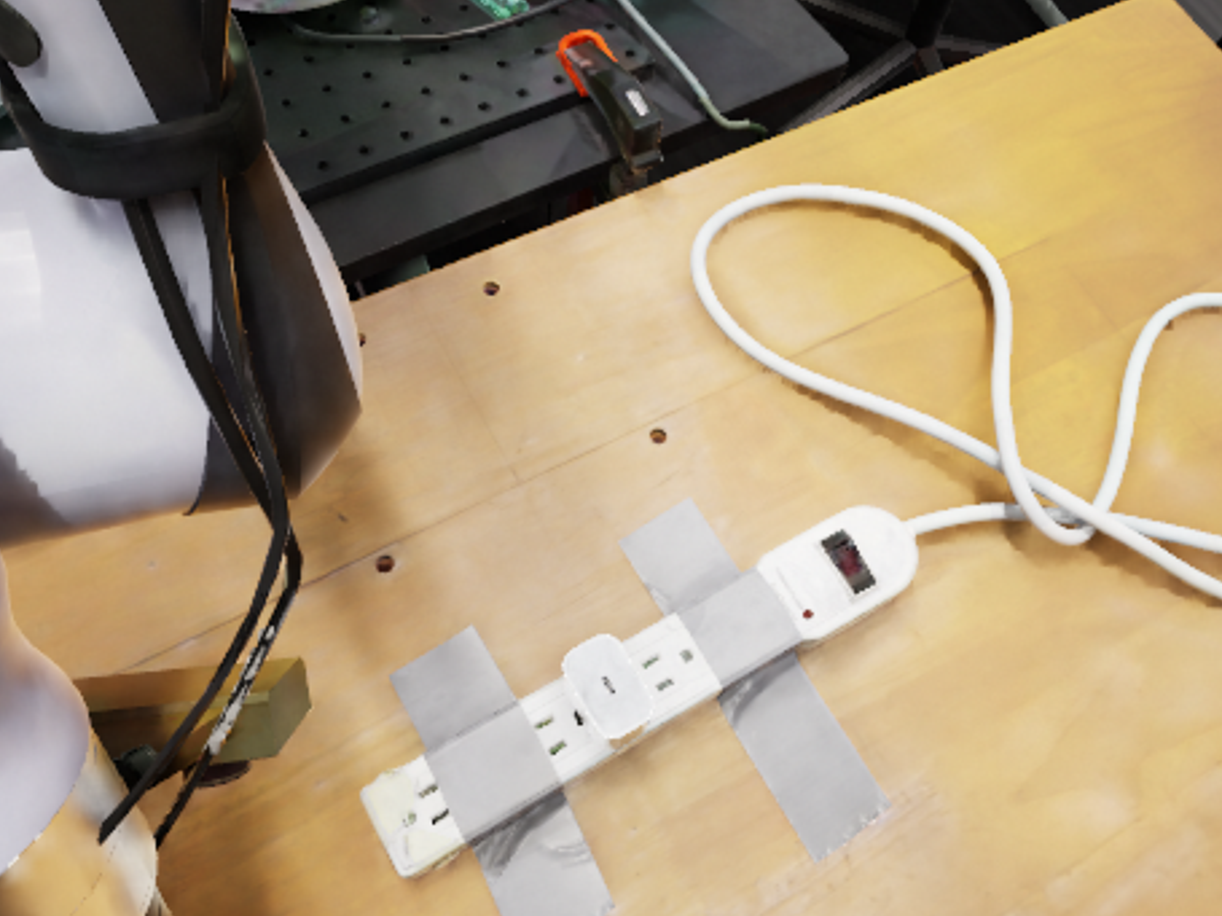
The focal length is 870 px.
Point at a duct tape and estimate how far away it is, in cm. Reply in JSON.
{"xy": [573, 895], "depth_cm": 39.6}
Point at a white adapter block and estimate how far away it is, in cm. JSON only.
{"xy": [608, 672], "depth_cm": 36.3}
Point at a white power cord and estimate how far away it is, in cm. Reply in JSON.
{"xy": [1094, 517], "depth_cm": 45.7}
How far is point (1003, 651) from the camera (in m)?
0.459
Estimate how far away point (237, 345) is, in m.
0.185
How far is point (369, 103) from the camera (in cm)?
51.6
